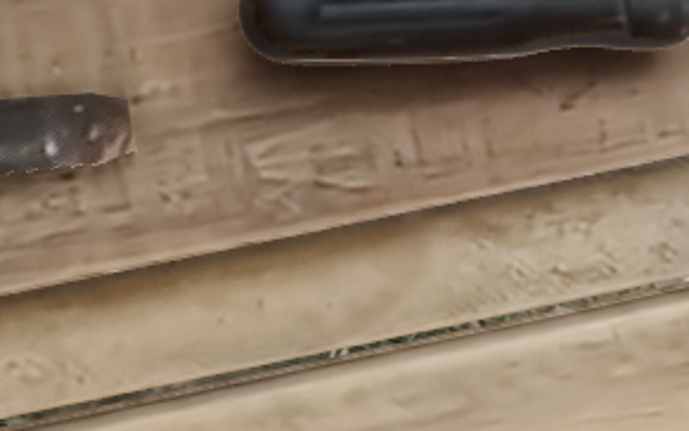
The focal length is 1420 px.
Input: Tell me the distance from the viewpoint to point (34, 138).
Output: 27.6 centimetres
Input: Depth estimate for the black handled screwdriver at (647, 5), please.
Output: 27.7 centimetres
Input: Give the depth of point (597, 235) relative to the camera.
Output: 31.0 centimetres
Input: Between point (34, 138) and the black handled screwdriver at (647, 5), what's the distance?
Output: 12.0 centimetres
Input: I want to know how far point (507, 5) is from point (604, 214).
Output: 6.1 centimetres
